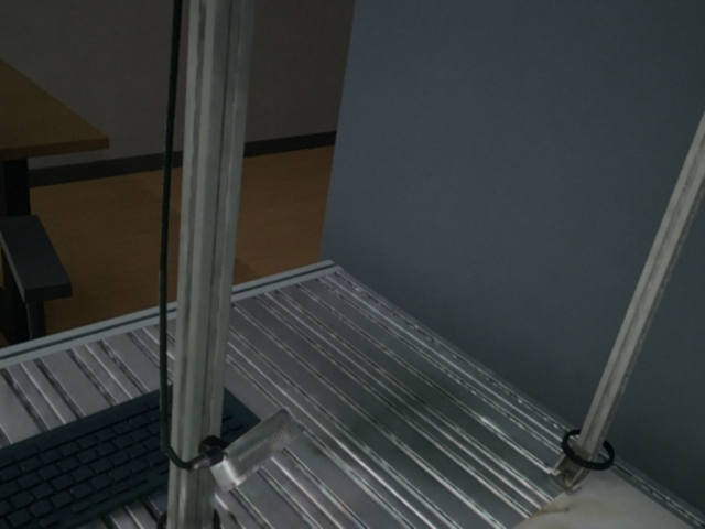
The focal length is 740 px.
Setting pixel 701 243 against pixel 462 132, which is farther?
pixel 462 132

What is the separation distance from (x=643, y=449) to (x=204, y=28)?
2.411 feet

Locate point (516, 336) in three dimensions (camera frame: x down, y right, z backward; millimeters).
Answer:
(99, 224, -1016)

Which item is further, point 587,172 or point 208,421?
point 587,172

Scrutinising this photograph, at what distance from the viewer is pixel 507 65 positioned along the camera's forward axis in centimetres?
93.2

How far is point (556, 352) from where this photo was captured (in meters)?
0.97

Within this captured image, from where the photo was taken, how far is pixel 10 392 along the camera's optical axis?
33.02 inches

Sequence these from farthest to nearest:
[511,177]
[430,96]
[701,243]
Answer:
[430,96] → [511,177] → [701,243]

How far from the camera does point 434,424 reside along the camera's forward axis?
0.90 metres

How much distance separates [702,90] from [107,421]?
71.4cm

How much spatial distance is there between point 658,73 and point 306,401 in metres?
0.55

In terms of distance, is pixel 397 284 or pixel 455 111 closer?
pixel 455 111

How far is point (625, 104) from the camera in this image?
0.83 meters

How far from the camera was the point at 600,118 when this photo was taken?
85.6 cm

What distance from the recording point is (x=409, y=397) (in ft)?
3.09

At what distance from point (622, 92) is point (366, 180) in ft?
1.45

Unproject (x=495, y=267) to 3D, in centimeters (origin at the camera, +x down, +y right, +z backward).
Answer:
(0.4, 19.6, -101.6)

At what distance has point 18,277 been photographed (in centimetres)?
115.9

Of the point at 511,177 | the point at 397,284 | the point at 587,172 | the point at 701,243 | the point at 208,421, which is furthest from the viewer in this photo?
the point at 397,284

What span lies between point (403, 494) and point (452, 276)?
0.38 metres

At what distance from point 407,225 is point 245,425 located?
433 millimetres

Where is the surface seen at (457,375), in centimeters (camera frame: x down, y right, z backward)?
(14.9, 14.2, -99.9)

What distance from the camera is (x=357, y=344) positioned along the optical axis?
40.53 inches
